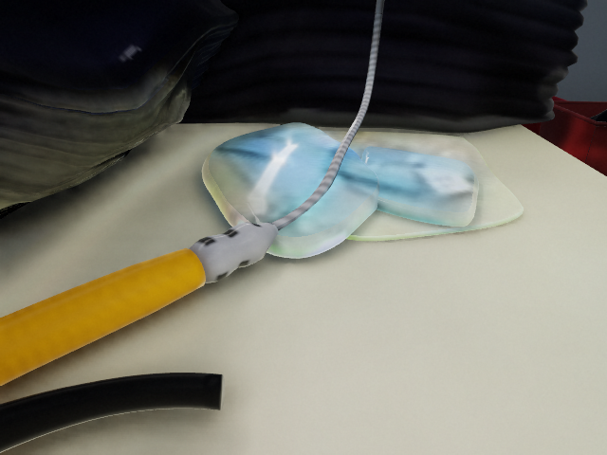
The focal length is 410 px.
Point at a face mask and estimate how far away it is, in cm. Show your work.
Pixel: (407, 193)
Opposite edges: (379, 180), (476, 197)
Span in the image = sqrt((476 - 379)^2 + (197 - 180)^2) = 98 px
Physical span: about 6.5 cm
Distance from the camera = focal length * physical span / span in the image = 410 * 6.5 / 98 = 27.2 cm
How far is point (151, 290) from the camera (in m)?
0.17
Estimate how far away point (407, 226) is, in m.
0.25
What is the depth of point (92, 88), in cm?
28.6
